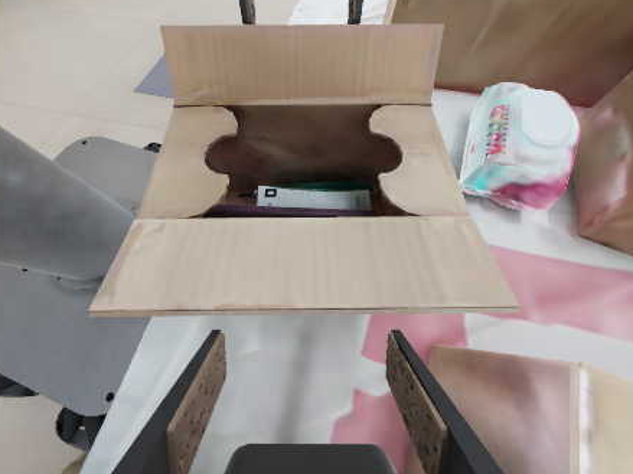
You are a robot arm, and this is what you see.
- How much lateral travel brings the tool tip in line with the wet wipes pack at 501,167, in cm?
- Looks like 22.1 cm to the right.
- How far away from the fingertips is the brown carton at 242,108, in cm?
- Close to 18.2 cm.
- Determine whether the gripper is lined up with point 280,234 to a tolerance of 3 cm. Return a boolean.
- false
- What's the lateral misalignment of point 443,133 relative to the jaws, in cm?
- That's 21.7 cm to the right.
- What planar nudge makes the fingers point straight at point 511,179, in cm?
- About 23.9 cm to the right and 8.6 cm up.
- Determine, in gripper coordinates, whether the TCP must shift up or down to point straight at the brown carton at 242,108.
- To aim directly at the brown carton at 242,108, the end effector must shift, in its own frame, up.
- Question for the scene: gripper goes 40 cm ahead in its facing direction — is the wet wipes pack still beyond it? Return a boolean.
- false
